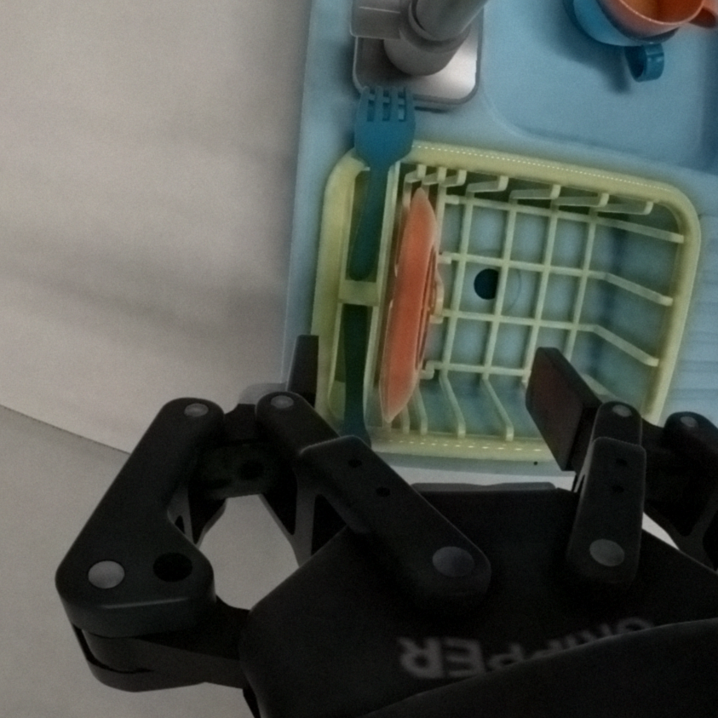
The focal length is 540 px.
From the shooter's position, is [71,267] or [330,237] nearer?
[330,237]

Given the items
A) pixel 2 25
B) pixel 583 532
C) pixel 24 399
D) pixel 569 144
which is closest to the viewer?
pixel 583 532

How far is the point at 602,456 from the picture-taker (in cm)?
9.9

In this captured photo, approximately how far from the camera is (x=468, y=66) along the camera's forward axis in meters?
0.19

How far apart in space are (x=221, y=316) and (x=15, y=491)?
179 millimetres

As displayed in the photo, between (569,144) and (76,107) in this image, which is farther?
(76,107)

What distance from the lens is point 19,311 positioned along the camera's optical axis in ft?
1.09

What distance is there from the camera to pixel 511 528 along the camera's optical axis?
0.09 m

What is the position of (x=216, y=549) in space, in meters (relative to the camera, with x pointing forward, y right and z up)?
(0.318, -0.086, -0.121)

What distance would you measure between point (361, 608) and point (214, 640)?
0.072 feet

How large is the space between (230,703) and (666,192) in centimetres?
30.9

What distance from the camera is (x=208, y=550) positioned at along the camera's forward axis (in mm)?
315

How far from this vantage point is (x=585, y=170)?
21.1 cm

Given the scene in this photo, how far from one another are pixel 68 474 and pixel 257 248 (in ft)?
0.66

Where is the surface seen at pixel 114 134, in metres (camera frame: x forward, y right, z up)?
(0.296, -0.153, 0.139)

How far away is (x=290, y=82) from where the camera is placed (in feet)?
0.95

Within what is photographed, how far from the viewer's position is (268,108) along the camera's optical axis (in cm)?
29.5
